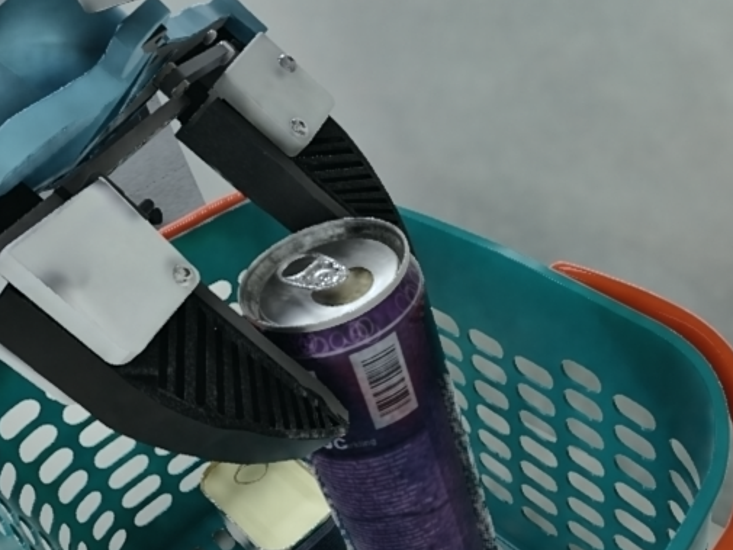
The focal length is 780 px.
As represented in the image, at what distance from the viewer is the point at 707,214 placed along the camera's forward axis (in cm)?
32.9

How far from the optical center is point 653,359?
312 millimetres

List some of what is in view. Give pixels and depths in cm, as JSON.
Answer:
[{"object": "teal basket", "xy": [549, 319], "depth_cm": 35.7}, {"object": "purple can", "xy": [343, 312], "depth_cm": 22.4}]

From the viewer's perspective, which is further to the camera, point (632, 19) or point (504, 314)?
point (504, 314)

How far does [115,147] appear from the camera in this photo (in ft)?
0.75

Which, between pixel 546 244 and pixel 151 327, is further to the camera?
pixel 546 244

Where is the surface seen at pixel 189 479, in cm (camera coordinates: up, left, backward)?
(-15.3, 13.0, -60.0)

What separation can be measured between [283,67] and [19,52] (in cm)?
8.7

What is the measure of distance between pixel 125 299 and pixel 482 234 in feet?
1.01

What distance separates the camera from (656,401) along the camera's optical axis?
1.054 ft

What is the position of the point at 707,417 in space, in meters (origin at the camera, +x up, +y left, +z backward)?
(-0.054, -0.130, -0.284)

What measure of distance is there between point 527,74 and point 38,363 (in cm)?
25.8

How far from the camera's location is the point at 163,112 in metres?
0.25

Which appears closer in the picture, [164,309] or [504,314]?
[164,309]

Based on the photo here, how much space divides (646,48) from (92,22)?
0.694 ft

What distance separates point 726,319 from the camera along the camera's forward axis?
13.95 inches

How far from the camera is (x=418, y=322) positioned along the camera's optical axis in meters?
0.23

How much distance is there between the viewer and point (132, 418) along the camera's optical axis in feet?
0.65
